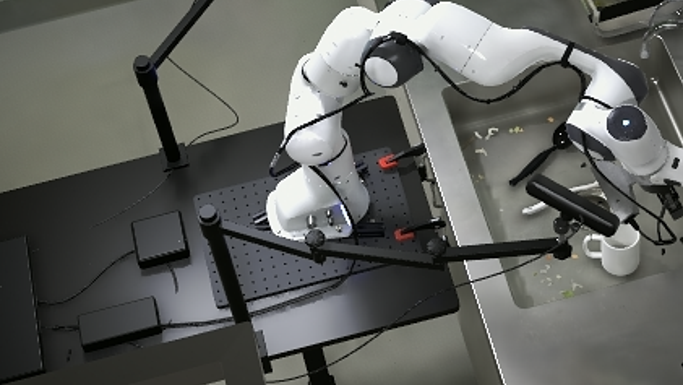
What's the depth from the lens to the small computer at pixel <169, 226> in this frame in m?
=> 3.66 meters
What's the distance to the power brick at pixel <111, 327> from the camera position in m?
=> 3.52 meters
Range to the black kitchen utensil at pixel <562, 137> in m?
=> 3.93 meters
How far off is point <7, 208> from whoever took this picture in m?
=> 3.79 meters
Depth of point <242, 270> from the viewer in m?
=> 3.60 meters
